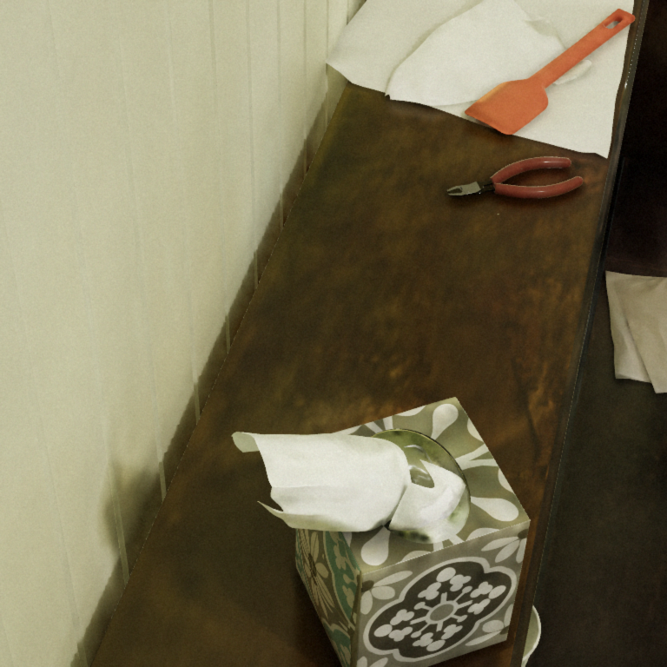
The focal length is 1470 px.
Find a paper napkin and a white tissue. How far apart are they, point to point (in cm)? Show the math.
Paper napkin: pixel (648, 334), depth: about 158.0 cm
White tissue: pixel (366, 474), depth: about 85.7 cm
Offset across the image: about 27.6 cm
Depth offset = 158.0 - 85.7 = 72.3 cm
Total distance = sqrt(offset across the image^2 + depth offset^2) = sqrt(27.6^2 + 72.3^2) = 77.4 cm
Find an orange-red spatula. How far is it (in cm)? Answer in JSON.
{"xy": [520, 102], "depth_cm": 141.4}
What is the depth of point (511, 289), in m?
1.241
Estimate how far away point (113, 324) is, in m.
0.941
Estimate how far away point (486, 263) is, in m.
1.262
